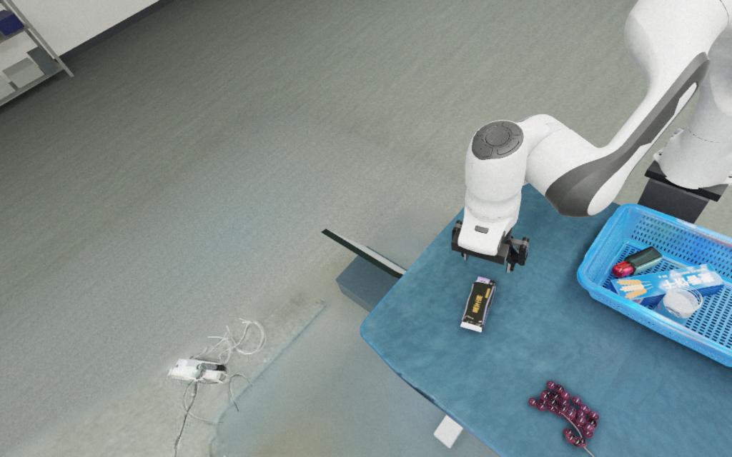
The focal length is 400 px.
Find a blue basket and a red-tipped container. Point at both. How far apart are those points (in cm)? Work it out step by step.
Blue basket: pixel (622, 227), depth ~ 96.0 cm
Red-tipped container: pixel (640, 262), depth ~ 91.3 cm
Offset in the image plane ~ 8.0 cm
Depth offset = 96.0 - 91.3 = 4.7 cm
Straight-line distance = sqrt(offset in the image plane**2 + depth offset**2) = sqrt(8.0**2 + 4.7**2) = 9.3 cm
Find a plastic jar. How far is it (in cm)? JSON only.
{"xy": [683, 307], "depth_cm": 78.4}
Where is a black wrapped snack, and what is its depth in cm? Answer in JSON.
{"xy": [485, 287], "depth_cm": 95.5}
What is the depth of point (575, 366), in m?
0.84
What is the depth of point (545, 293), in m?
0.96
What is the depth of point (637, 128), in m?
0.53
